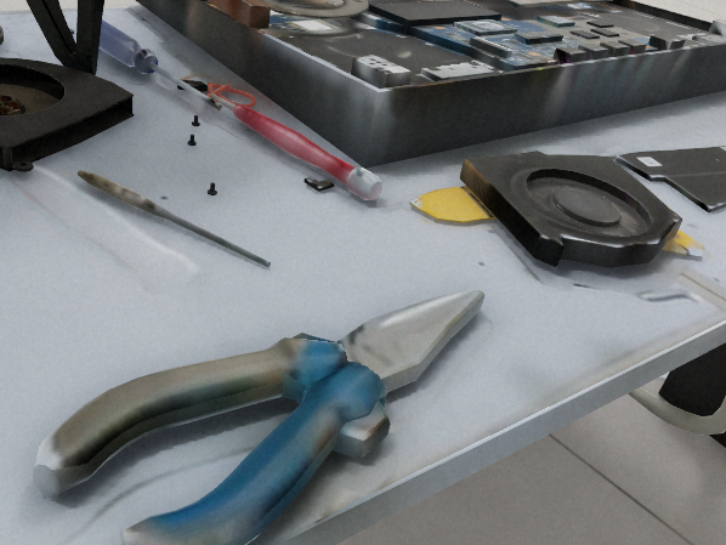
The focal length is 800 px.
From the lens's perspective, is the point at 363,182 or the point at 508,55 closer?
the point at 363,182

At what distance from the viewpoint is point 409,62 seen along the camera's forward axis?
43.8 cm

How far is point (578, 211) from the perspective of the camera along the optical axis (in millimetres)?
359

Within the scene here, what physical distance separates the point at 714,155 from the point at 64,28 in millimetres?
362

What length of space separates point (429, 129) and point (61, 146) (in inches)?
6.81

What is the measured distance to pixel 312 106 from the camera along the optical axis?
0.41 metres

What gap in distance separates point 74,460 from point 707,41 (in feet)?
1.74

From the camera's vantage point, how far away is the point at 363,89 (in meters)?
0.37

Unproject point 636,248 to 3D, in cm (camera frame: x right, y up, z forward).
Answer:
(11.4, 1.0, 34.0)

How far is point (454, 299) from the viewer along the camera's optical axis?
11.38 inches

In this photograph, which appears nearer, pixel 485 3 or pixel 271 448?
pixel 271 448

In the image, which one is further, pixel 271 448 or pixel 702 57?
pixel 702 57

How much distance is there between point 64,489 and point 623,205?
28.2 centimetres

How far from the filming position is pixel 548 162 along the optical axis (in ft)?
1.30

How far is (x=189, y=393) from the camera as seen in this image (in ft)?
0.72

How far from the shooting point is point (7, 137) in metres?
0.33

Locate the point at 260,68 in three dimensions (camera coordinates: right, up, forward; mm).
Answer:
(-56, 109, 438)

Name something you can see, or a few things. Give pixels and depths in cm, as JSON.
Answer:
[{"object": "black cover plate", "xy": [705, 179], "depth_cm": 44.2}, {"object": "red screwdriver", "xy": [369, 188], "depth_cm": 35.3}, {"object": "pliers", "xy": [329, 410], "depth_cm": 22.4}, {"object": "black laptop fan", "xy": [64, 113], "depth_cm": 35.6}]
